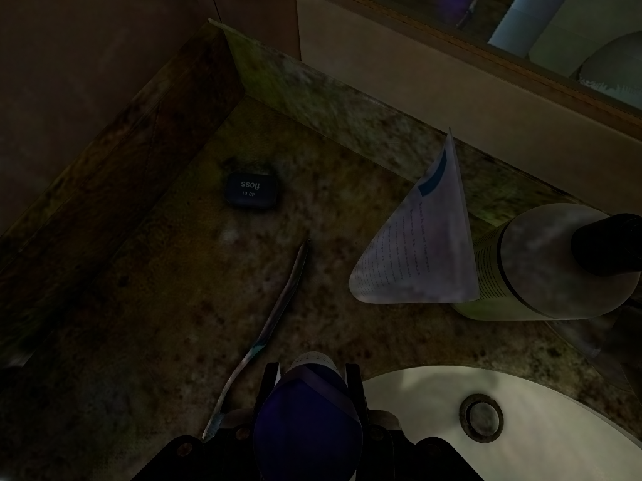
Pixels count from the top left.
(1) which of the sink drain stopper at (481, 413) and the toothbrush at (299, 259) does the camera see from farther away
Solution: The sink drain stopper, by depth.
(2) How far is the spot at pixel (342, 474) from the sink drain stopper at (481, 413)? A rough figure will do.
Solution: It's about 0.38 metres.
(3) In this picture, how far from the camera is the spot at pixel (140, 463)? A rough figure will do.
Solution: About 0.23 metres from the camera.
